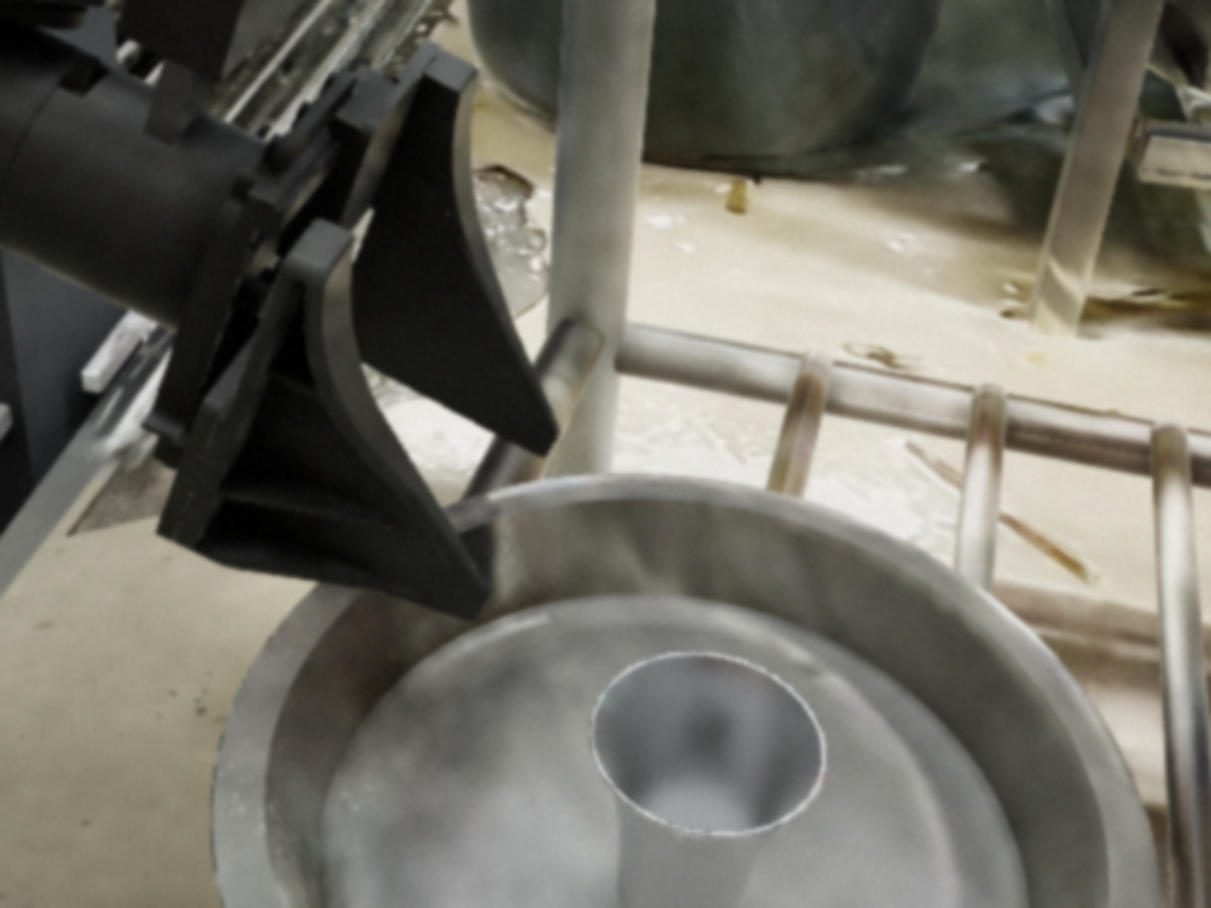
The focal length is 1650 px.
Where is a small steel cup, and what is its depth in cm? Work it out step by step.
Pixel: (675, 768)
Edge pixels: (604, 780), (822, 780)
Span in the image = 822 - 604 = 218 px
True span: about 5.7 cm
Depth = focal length * true span / span in the image = 1650 * 5.7 / 218 = 43.1 cm
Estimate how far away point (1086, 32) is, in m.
1.005
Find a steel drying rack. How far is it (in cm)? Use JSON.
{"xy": [593, 316], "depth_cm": 72.0}
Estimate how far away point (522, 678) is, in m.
0.544
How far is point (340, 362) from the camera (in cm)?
39.3
